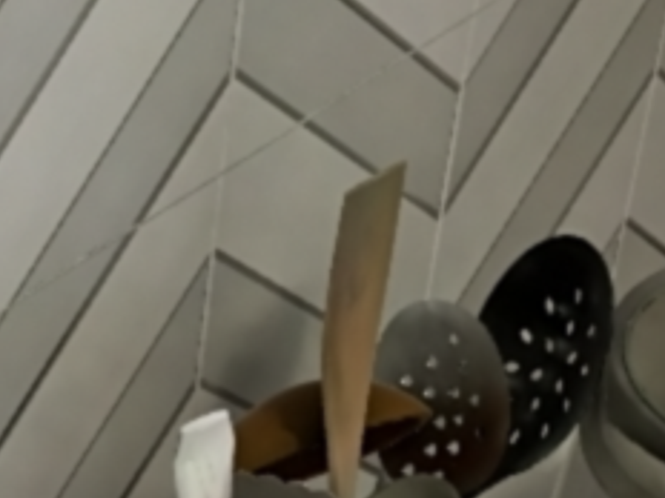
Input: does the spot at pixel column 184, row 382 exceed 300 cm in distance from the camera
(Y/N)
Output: N
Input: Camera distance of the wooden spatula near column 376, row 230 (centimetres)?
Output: 126 cm
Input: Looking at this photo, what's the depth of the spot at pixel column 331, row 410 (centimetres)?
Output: 126 cm
